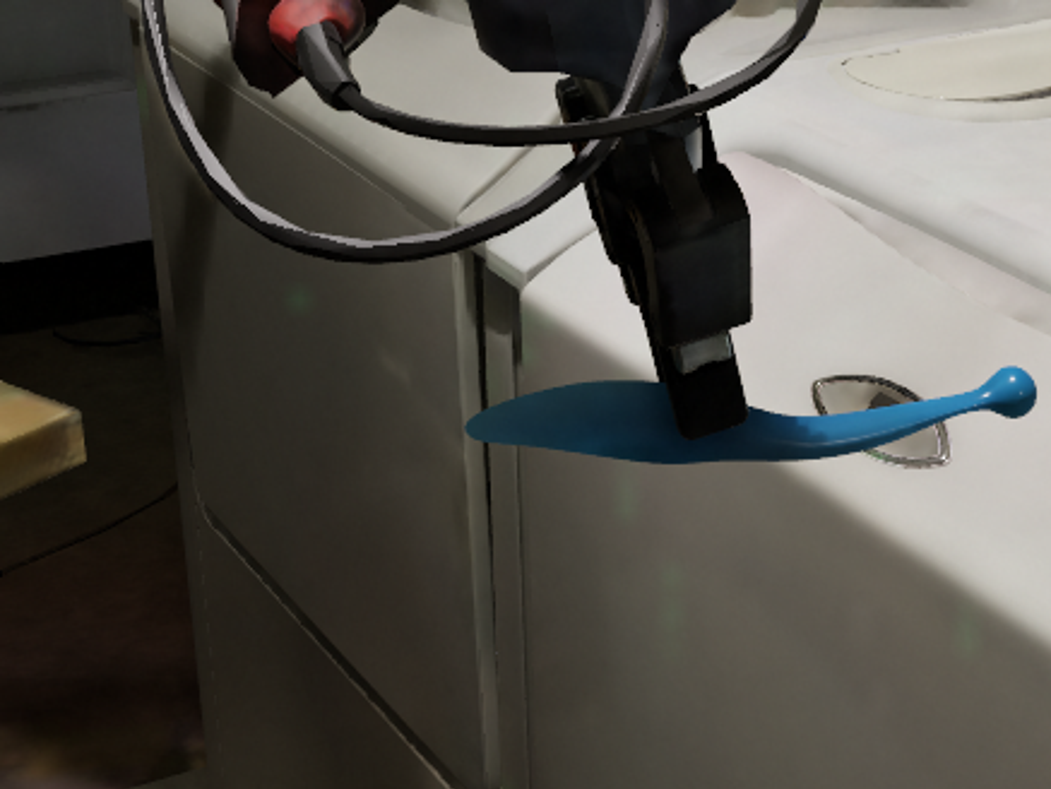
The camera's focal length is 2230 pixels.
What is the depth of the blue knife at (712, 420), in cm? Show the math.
Real span ~ 17.6 cm
Endpoints: (464, 429), (1031, 409)
Span in the image = sqrt((1031 - 464)**2 + (429 - 409)**2) = 567 px
Distance from the camera = focal length * real span / span in the image = 2230 * 17.6 / 567 = 69.2 cm
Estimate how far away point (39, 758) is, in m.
2.285
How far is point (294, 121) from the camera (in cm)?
148.8
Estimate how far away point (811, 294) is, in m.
1.065
